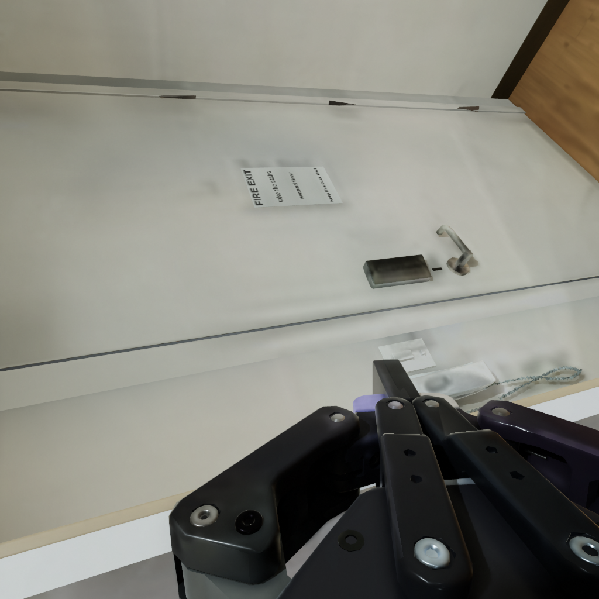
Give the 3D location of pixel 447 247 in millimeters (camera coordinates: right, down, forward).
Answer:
(413, -145, 1103)

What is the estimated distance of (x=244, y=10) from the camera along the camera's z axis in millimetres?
1246

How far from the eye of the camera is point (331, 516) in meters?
0.112

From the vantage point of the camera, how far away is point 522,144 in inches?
62.52

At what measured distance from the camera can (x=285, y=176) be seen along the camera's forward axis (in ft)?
3.752

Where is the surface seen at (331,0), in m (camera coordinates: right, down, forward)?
(0.105, -0.983, 1.298)

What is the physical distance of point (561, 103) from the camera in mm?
1632

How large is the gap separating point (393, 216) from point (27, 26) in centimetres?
117.1

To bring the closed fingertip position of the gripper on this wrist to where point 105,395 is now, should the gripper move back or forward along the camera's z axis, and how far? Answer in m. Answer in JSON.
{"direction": "forward", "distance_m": 0.517}

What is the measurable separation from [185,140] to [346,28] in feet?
2.399

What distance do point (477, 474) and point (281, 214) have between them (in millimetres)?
998

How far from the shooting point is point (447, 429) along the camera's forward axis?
0.107 meters

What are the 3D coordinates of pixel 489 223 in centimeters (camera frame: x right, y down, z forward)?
(58.5, -23.5, 121.6)

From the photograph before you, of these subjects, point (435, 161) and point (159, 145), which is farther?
point (435, 161)

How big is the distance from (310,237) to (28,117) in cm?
83.3

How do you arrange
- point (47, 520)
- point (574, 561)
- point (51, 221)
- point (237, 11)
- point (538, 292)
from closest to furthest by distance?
point (574, 561) → point (47, 520) → point (51, 221) → point (538, 292) → point (237, 11)

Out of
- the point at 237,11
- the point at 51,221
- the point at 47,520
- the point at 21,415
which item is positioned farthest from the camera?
the point at 237,11

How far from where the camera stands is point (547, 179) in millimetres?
1456

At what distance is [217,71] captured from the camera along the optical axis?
53.87 inches

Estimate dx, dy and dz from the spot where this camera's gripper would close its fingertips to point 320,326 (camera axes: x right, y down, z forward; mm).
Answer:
(10, 25, 689)

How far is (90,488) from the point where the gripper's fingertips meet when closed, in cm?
61.2

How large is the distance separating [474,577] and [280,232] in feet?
3.162

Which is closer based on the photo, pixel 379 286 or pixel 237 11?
pixel 379 286

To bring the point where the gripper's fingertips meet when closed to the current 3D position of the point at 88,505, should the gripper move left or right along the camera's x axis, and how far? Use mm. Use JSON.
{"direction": "left", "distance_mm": 350}

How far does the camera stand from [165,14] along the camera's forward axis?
1192mm

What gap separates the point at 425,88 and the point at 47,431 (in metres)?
1.790

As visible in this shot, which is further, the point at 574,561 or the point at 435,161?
the point at 435,161
